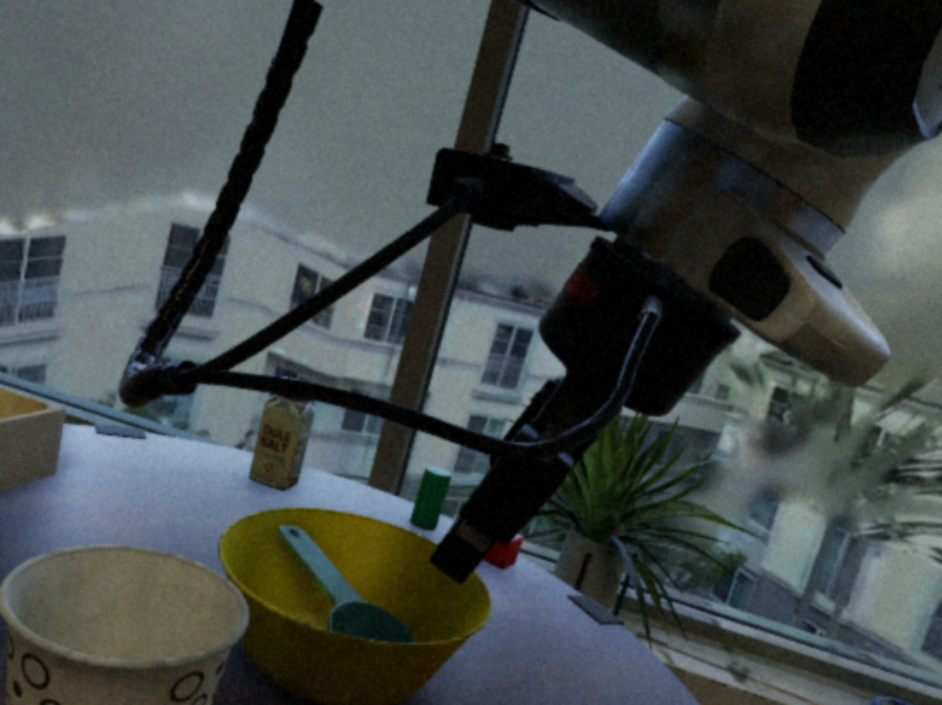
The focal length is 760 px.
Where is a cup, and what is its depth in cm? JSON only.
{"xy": [104, 610], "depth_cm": 32.2}
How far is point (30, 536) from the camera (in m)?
0.546
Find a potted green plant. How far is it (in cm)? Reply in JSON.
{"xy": [614, 470], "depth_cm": 109.7}
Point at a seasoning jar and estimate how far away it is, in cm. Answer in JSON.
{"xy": [272, 460], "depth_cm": 76.6}
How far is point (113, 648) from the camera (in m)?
0.328
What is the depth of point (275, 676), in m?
0.438
